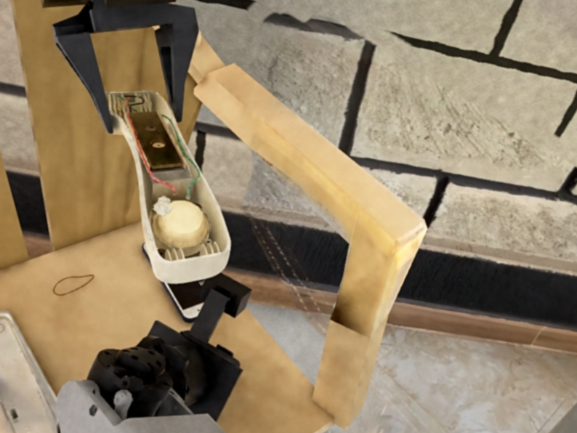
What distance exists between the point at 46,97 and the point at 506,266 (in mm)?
932

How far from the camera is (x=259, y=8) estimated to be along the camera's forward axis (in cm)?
86.4

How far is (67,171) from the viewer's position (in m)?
0.70

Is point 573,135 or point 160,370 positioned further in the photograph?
point 573,135

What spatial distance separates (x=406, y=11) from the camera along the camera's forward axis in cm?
84.5

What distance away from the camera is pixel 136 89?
2.298ft

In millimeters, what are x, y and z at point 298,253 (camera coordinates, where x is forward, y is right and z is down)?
(1180, 22, 80)

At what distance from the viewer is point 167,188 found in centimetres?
37.8

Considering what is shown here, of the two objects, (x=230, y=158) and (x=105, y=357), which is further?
(x=230, y=158)

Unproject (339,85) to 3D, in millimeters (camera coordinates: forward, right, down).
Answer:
(937, 87, -226)

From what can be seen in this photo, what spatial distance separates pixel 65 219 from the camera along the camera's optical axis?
28.57 inches

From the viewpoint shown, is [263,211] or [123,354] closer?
[123,354]

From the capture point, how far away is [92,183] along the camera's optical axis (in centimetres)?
72.8

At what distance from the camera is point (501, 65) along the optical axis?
885 millimetres

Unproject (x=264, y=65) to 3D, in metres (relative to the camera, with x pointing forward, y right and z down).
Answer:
(0.926, -0.041, -0.255)

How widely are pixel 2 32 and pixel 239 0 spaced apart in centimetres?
40.6

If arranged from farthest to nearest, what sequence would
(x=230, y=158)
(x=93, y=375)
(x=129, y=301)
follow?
(x=230, y=158) > (x=129, y=301) > (x=93, y=375)

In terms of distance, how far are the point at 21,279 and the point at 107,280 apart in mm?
100

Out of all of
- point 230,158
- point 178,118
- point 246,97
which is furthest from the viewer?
point 230,158

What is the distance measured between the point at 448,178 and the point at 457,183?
0.072 feet

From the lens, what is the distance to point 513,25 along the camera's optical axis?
84.1 centimetres

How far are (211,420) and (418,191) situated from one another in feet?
2.44

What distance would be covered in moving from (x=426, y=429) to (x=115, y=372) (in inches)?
33.83
